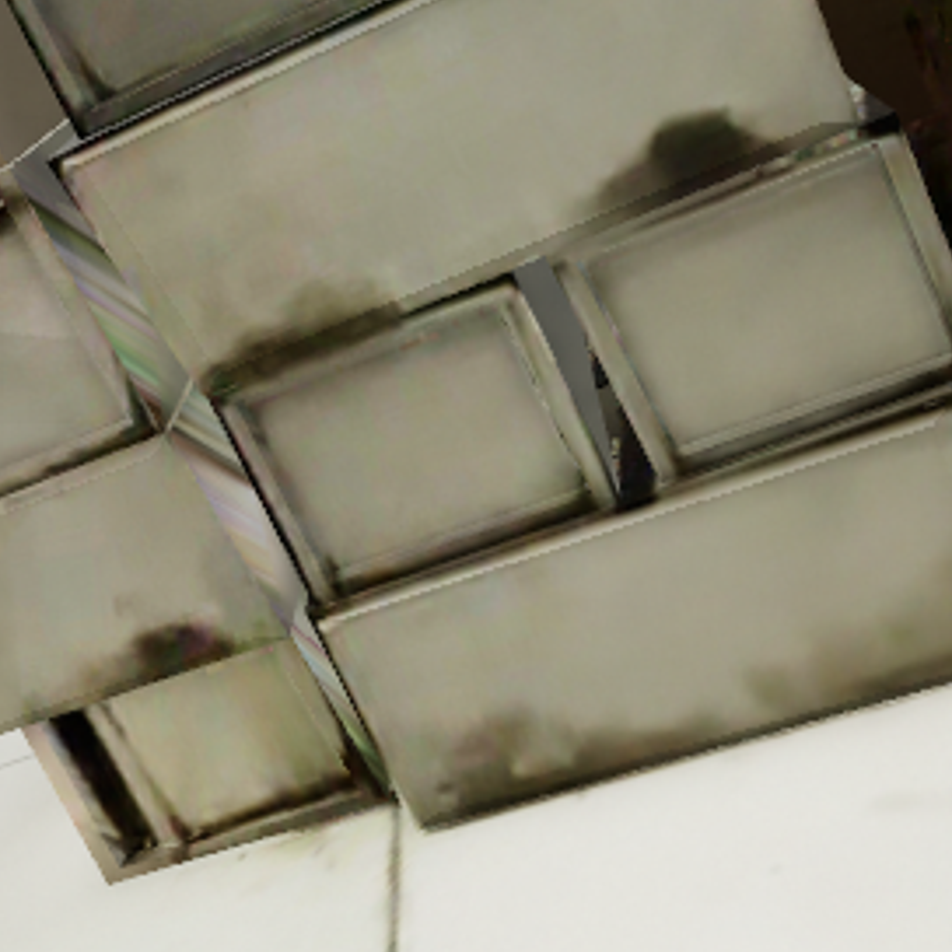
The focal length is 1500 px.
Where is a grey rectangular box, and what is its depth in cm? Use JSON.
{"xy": [680, 337], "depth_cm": 46.3}
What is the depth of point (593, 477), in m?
0.48
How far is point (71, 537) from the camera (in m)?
0.52
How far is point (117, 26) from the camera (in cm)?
45.4
